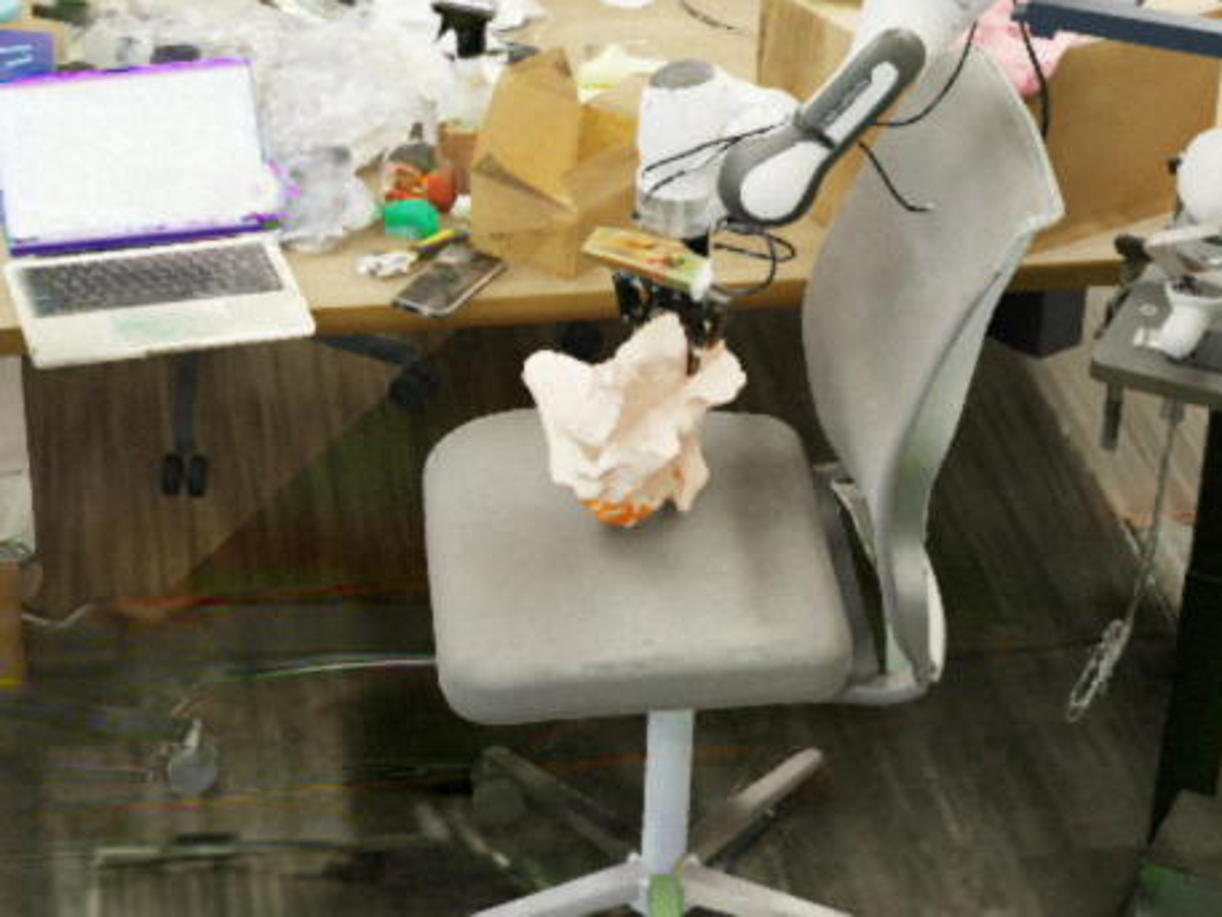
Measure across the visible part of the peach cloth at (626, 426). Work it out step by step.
Real span ≈ 20.4 cm
Edges: (551, 448), (735, 396)
Apparent span = sqrt((735 - 551)^2 + (448 - 396)^2) = 191 px
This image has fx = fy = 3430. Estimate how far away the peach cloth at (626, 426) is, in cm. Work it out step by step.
Distance from the camera = focal length * real span / apparent span = 3430 * 20.4 / 191 = 366.3 cm
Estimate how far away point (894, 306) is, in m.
3.596
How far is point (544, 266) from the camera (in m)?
3.920
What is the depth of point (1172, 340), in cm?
345.2
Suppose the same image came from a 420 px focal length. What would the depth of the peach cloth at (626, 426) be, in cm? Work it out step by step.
Distance from the camera = focal length * real span / apparent span = 420 * 20.4 / 191 = 44.9 cm
